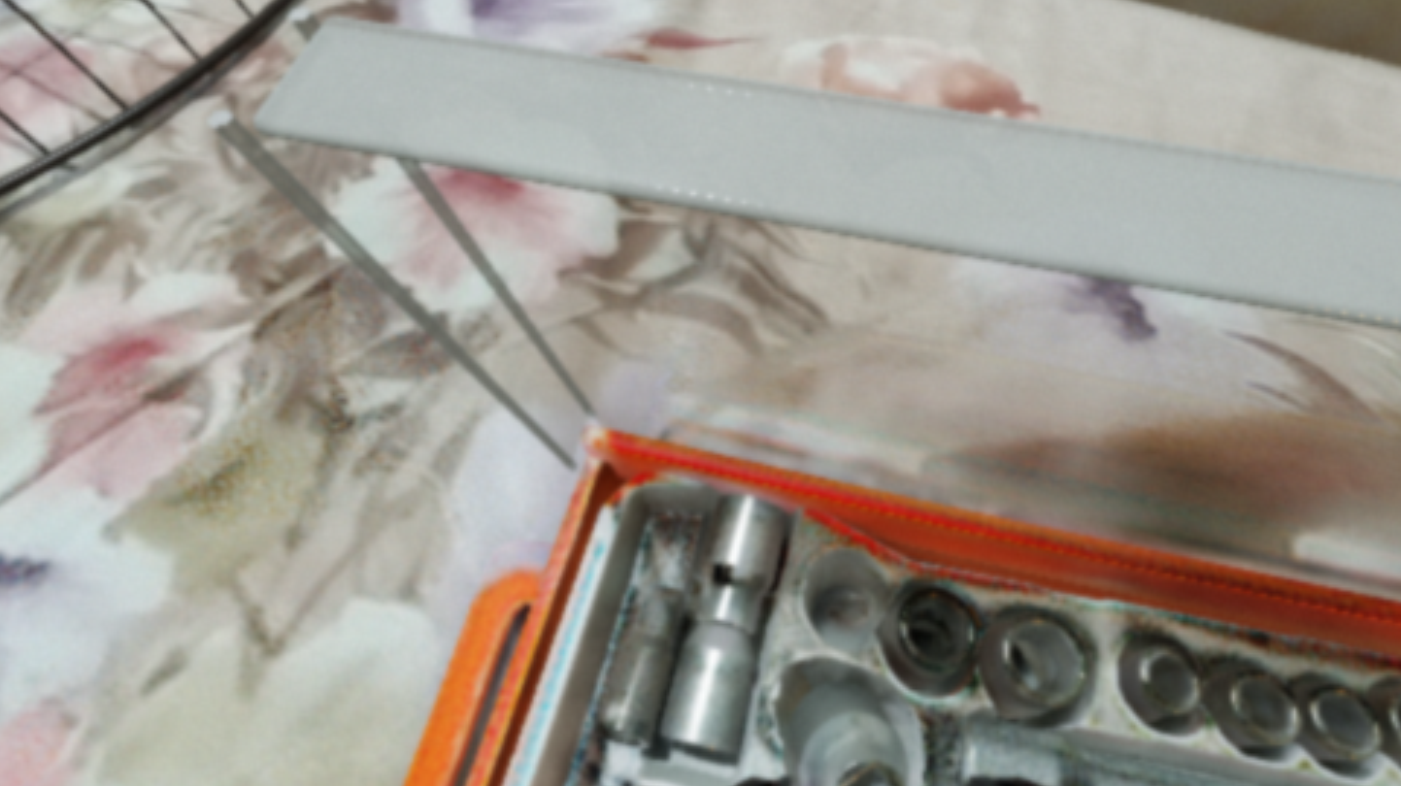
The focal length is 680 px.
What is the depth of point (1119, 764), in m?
0.105
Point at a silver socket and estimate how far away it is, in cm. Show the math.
Position in the image: (849, 743)
Opposite edges: (798, 783), (905, 748)
Apparent size = √((905 − 798)² + (783 − 748)²) = 113 px
True size ≈ 1.7 cm
Distance = focal length × true size ÷ apparent size = 680 × 1.7 ÷ 113 = 10.2 cm
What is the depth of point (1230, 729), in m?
0.106
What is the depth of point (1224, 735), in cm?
10.8
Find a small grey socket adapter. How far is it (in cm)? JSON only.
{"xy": [645, 644], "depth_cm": 11.3}
